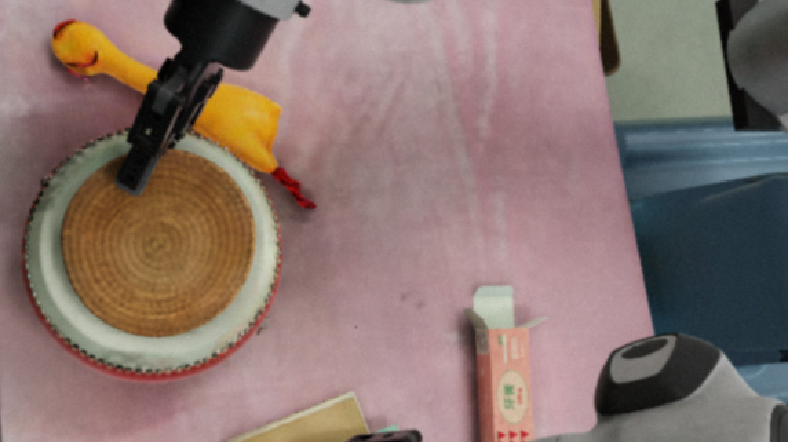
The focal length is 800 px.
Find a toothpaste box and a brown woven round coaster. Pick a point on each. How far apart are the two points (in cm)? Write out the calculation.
Toothpaste box: pixel (498, 428), depth ≈ 81.2 cm
Brown woven round coaster: pixel (181, 270), depth ≈ 65.8 cm
Gap across the image ≈ 33.7 cm
Depth gap = 81.2 - 65.8 = 15.4 cm
Straight-line distance = sqrt(gap across the image^2 + depth gap^2) = sqrt(33.7^2 + 15.4^2) = 37.1 cm
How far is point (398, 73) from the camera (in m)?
0.90
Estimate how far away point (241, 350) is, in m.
0.80
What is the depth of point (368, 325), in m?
0.84
